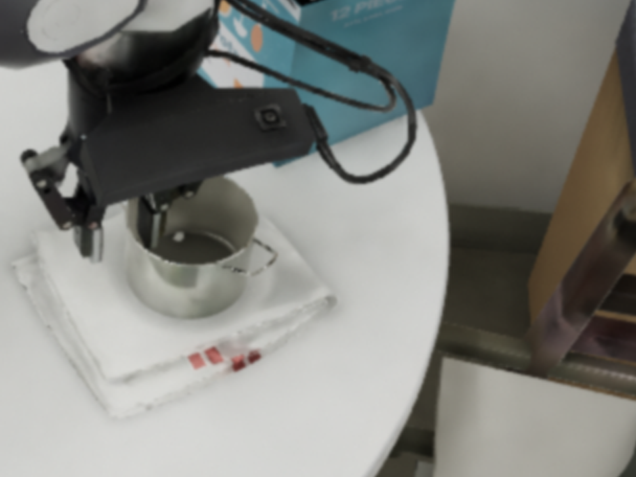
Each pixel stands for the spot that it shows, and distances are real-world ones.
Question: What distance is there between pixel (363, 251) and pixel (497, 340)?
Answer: I'd say 7.8 inches.

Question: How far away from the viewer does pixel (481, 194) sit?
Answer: Close to 82.5 inches.

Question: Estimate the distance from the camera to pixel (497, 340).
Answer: Depth: 49.6 inches.

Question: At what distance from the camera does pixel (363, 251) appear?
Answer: 44.2 inches or so.

